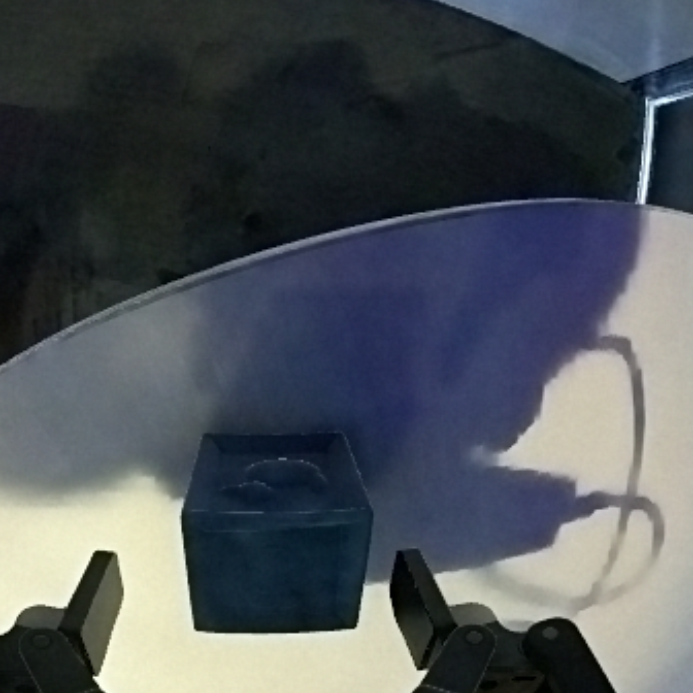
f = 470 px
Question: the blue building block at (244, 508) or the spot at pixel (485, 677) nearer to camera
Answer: the spot at pixel (485, 677)

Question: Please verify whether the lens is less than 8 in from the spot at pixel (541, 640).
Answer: yes

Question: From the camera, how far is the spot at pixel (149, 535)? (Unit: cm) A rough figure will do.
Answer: 18 cm

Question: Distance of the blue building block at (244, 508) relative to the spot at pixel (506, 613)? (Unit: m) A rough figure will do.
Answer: 0.19 m

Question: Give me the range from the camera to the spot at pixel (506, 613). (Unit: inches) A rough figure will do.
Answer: 9 in

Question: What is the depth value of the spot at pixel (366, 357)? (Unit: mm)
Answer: 173 mm

